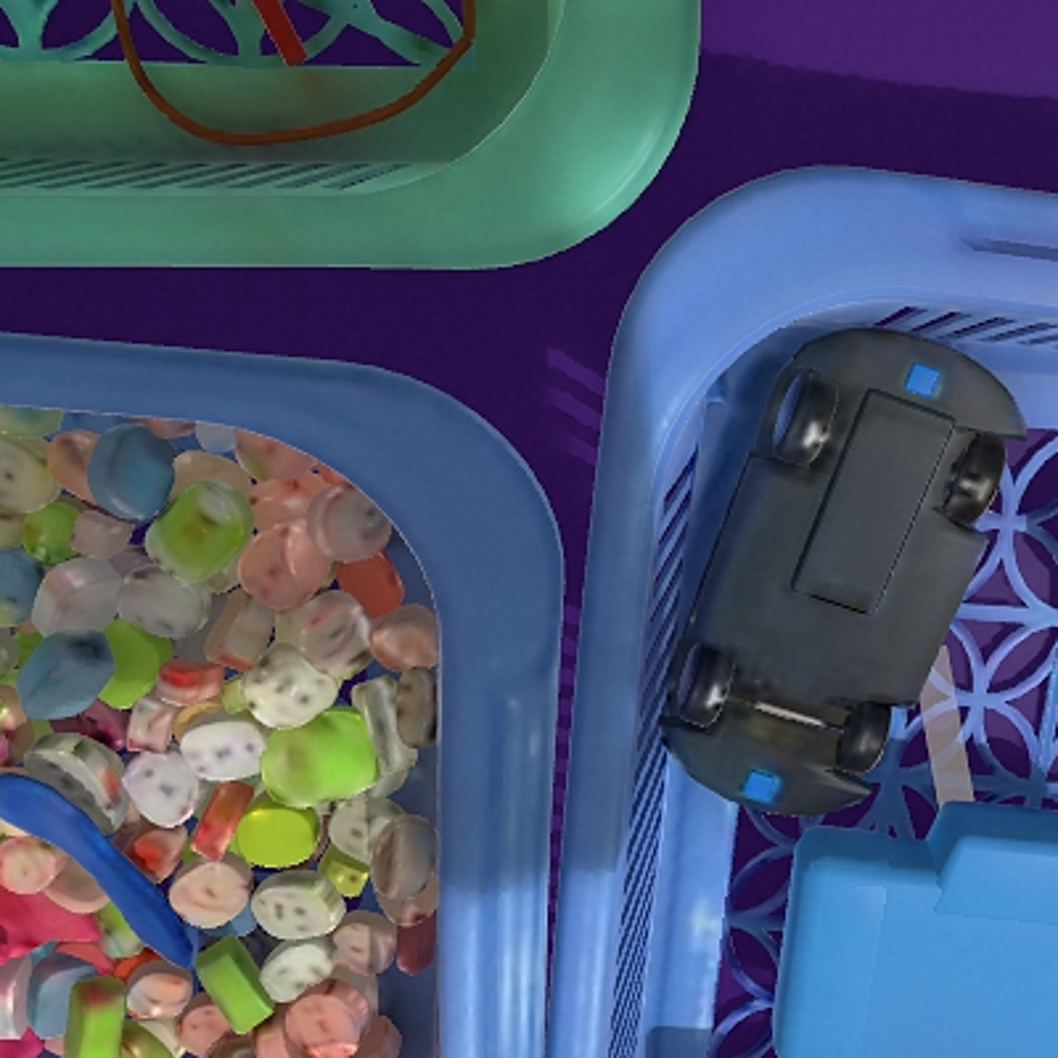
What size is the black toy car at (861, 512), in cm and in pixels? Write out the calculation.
Physical span ≈ 6.7 cm
Edge pixels: (752, 808), (926, 338)
Span in pixels = √((926 − 752)² + (808 − 338)²) = 501 px
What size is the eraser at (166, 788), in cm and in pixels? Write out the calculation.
Physical span ≈ 1.2 cm
Edge pixels: (137, 754), (190, 816)
Span in pixels = √((190 − 137)² + (816 − 754)²) = 82 px
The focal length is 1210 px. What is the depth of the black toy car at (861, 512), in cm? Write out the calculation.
Depth = focal length × physical span ÷ span in pixels = 1210 × 6.7 ÷ 501 = 16.2 cm
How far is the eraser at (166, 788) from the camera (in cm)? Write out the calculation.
Depth = focal length × physical span ÷ span in pixels = 1210 × 1.2 ÷ 82 = 17.7 cm
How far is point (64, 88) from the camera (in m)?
0.154
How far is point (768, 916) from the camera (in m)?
0.188
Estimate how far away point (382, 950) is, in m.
0.185
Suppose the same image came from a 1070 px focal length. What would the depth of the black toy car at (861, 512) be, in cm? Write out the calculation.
Depth = focal length × physical span ÷ span in pixels = 1070 × 6.7 ÷ 501 = 14.3 cm
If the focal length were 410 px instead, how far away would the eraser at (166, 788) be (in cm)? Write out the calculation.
Depth = focal length × physical span ÷ span in pixels = 410 × 1.2 ÷ 82 = 6.0 cm
